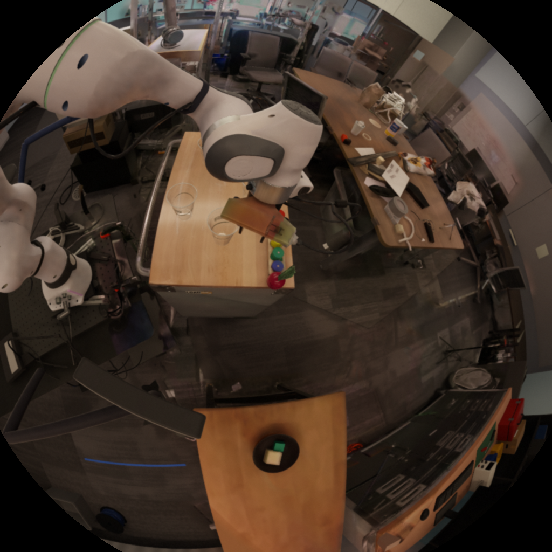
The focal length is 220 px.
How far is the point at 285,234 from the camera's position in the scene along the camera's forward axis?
0.38 meters

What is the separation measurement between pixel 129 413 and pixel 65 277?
0.44m

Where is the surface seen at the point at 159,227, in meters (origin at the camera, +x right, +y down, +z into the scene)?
(-0.376, -0.157, 0.621)

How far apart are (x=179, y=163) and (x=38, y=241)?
0.58m

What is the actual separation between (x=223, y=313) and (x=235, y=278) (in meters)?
0.58

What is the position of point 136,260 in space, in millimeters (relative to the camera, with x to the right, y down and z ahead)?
(-439, -50, 590)

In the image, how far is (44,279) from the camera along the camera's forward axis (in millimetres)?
338

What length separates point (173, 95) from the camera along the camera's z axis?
0.21 meters

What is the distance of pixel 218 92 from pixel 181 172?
1.752ft

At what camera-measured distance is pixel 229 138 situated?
0.23m

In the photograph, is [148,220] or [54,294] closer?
[54,294]

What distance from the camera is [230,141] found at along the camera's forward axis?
0.23 meters

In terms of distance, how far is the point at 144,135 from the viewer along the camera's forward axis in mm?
222

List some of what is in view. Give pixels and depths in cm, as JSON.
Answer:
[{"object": "black bowl", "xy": [290, 456], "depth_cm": 61.6}, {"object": "grey tape roll", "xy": [398, 208], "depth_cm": 111.8}, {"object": "snack bag", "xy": [413, 165], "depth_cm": 145.9}]

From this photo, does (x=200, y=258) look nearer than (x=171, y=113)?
No

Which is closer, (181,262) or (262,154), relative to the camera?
(262,154)

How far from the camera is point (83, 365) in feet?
0.56

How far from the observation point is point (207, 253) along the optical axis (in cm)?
64.2
